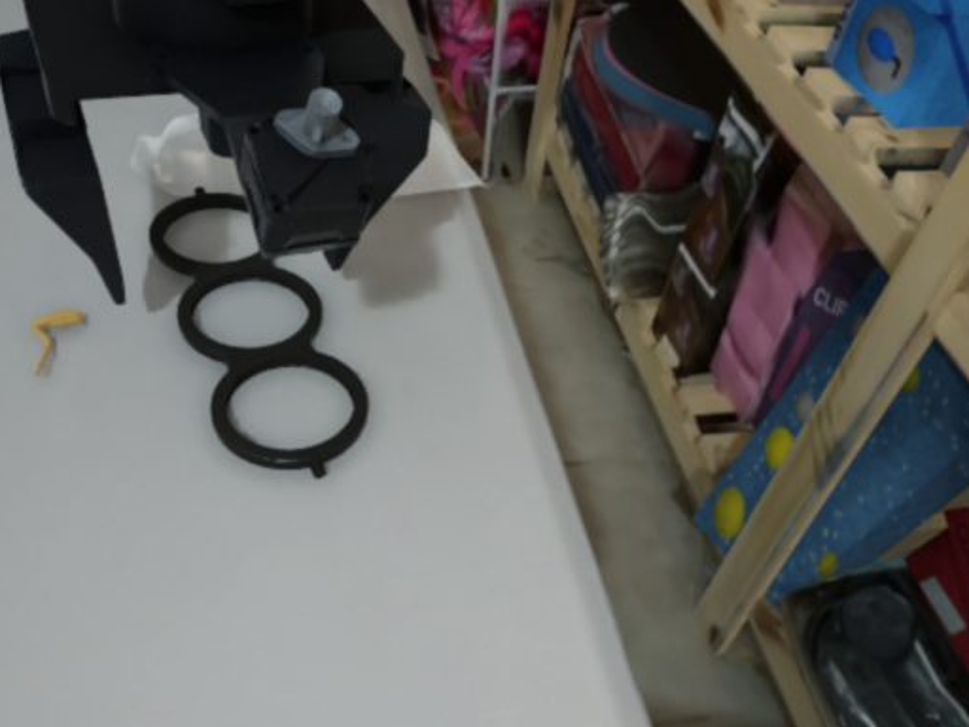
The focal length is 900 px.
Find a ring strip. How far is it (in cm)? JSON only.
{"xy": [203, 284], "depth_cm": 35.9}
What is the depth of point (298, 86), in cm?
24.8
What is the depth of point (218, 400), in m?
0.32
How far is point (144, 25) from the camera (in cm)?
25.0
